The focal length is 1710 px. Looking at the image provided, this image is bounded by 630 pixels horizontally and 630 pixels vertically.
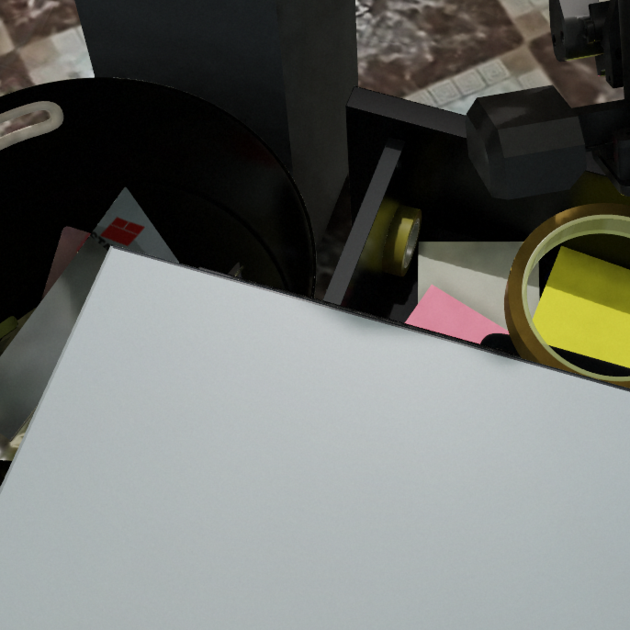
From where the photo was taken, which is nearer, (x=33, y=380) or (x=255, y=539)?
(x=255, y=539)

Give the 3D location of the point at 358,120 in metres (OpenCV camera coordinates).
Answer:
(0.026, -0.118, 1.034)

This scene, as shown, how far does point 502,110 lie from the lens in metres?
0.712

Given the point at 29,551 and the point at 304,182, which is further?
the point at 304,182

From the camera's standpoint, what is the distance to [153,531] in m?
0.655

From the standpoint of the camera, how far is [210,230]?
1.151 metres

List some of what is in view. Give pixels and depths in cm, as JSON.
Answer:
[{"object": "small tape roll", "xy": [404, 248], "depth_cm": 105.8}]

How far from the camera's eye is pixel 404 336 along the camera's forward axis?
69.0 centimetres

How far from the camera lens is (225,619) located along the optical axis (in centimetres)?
63.7

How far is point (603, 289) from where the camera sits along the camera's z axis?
105.9cm

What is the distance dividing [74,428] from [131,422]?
0.023m

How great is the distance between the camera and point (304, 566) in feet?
2.117

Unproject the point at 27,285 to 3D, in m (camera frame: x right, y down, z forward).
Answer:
(-0.201, -0.021, 1.191)

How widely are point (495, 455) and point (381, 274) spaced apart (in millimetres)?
431

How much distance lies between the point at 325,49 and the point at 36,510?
591 mm

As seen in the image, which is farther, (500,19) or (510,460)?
(500,19)

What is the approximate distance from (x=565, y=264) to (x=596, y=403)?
403 mm

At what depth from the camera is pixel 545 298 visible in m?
1.053
